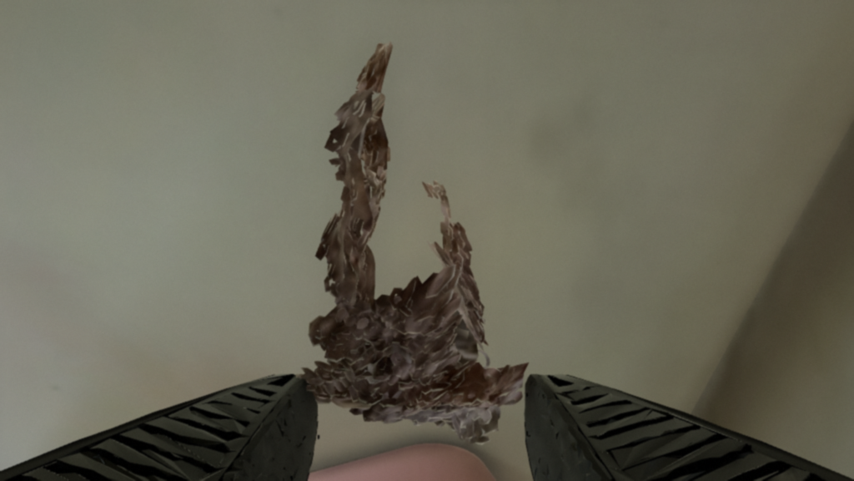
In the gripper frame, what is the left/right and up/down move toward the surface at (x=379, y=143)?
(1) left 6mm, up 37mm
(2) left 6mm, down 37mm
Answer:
(1) left 6mm, up 37mm
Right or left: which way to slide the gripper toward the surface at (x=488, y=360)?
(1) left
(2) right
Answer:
(2) right
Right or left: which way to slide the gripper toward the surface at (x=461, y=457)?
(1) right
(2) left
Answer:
(1) right
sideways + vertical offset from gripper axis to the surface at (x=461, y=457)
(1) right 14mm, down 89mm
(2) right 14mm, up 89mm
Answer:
(1) right 14mm, down 89mm
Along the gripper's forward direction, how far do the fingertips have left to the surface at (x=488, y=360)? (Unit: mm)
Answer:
19mm
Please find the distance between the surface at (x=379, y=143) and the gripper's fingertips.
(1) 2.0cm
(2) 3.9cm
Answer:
(2) 3.9cm
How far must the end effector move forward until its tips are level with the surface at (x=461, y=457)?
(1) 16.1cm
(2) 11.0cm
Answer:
(2) 11.0cm
